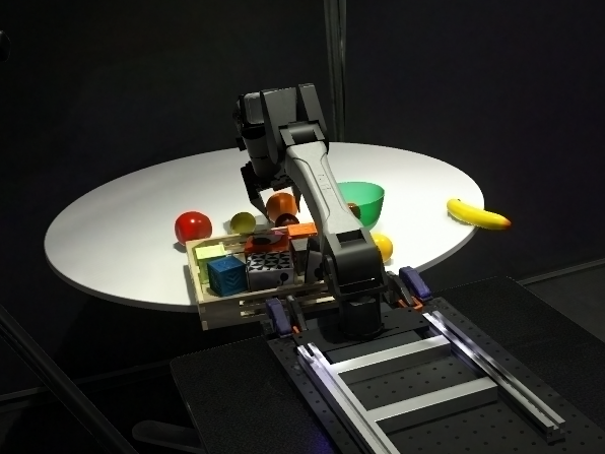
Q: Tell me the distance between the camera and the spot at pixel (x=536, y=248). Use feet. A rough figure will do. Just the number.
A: 10
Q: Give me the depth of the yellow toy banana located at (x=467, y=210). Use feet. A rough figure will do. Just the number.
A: 6
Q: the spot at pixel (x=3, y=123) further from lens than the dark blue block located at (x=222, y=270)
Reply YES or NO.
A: YES
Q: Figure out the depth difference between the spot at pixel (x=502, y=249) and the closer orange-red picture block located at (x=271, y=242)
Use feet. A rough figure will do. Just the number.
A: 5
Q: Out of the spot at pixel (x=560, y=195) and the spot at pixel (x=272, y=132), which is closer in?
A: spot at pixel (x=272, y=132)
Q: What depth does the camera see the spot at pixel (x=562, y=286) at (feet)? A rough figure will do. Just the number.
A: 10
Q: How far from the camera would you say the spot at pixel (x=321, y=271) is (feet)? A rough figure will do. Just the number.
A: 5
